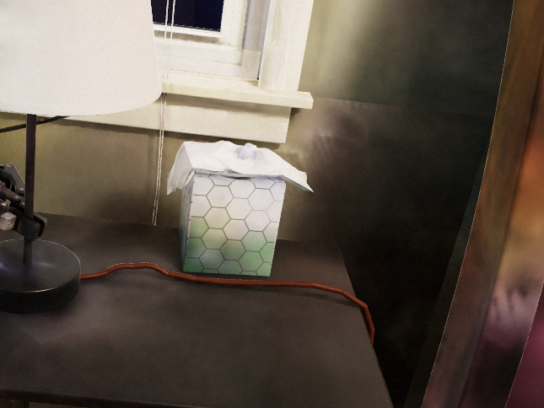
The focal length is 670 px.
Q1. Of the spot at pixel column 331, row 222 and the lamp cord near column 205, row 280, which has the smaller depth?
A1. lamp cord near column 205, row 280

Q2. Checking: how far is the white tissue near column 227, row 163 from my camera right now? Give it in centimetres.
A2. 80.1

Q3. does the camera sit more than 100 cm from the table lamp near column 47, row 29
True or false?
A3. false

Q4. Estimate the distance that separates the white tissue near column 227, row 163 and the lamp cord near column 205, row 280. Give it in centimetres.
A4. 14.3

Q5. Camera-to-spot at pixel column 377, row 61 range? Give it in centimetres.
A5. 98.2

Q6. So which is further, the spot at pixel column 375, row 332 or the spot at pixel column 491, row 183?
A6. spot at pixel column 375, row 332

Q7. Would the spot at pixel column 92, row 223 be more than 70 cm from the camera in this shot? True or false?
A7. true

Q8. Is the spot at pixel column 407, row 178 less than 200 cm away from where the picture was taken? True or false?
A8. true

